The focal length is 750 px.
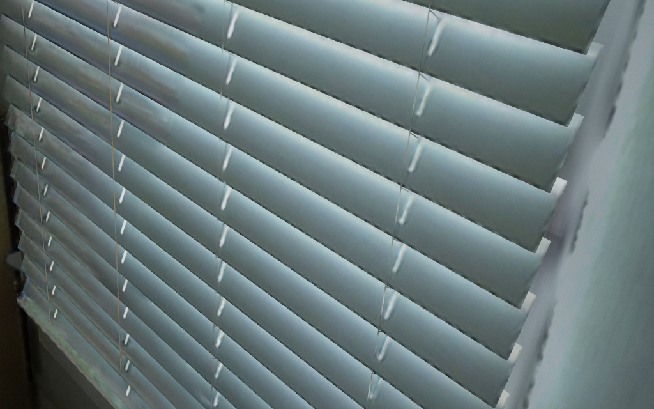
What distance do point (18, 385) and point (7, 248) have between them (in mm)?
322

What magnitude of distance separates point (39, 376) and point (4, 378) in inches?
2.62

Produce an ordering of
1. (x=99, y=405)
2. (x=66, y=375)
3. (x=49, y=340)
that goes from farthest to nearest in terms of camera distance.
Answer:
1. (x=66, y=375)
2. (x=49, y=340)
3. (x=99, y=405)

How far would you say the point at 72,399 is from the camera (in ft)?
4.672

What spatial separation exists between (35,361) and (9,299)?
6.03 inches

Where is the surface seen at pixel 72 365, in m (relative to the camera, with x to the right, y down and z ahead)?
(-0.429, 0.271, 1.271)

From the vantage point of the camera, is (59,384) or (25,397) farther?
(25,397)

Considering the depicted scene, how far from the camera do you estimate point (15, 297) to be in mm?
1463

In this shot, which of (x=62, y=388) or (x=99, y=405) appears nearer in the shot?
(x=99, y=405)

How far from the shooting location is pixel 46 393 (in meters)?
1.525

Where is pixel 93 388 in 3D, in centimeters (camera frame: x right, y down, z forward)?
(-38.0, 29.9, 122.8)

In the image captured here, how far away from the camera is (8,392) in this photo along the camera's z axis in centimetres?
153.6

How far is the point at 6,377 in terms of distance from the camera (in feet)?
4.981

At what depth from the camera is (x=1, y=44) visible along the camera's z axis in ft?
4.141

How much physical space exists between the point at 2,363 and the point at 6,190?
1.226 ft

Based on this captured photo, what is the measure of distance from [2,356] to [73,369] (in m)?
0.308

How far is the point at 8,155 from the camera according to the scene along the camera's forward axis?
134.3cm

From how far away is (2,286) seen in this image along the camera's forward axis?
56.49 inches

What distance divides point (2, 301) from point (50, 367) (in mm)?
157

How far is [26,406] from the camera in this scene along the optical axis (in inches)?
61.86

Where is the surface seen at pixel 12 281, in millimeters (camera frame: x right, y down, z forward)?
(-603, 148, 1445)

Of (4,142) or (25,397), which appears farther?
(25,397)

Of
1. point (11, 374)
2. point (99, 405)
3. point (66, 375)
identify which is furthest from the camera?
point (11, 374)
